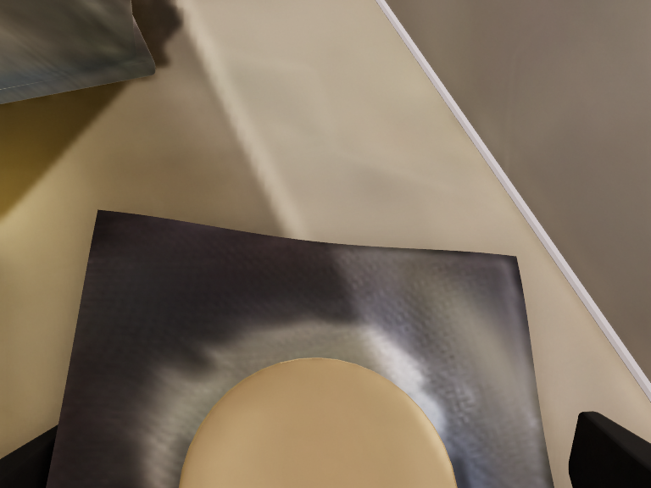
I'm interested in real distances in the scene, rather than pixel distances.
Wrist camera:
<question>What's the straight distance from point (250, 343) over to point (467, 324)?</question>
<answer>Straight line: 1.8 inches.</answer>
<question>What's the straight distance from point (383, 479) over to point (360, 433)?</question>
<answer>Straight line: 0.3 inches.</answer>
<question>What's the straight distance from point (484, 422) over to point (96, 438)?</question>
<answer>Straight line: 2.8 inches.</answer>
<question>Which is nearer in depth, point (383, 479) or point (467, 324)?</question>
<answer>Point (383, 479) is the nearer one.</answer>
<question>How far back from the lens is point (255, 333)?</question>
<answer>The camera is 4.8 inches from point (255, 333).</answer>
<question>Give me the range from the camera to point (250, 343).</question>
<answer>The camera is 4.7 inches from point (250, 343).</answer>
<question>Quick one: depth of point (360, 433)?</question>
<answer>Close to 4.2 inches.</answer>
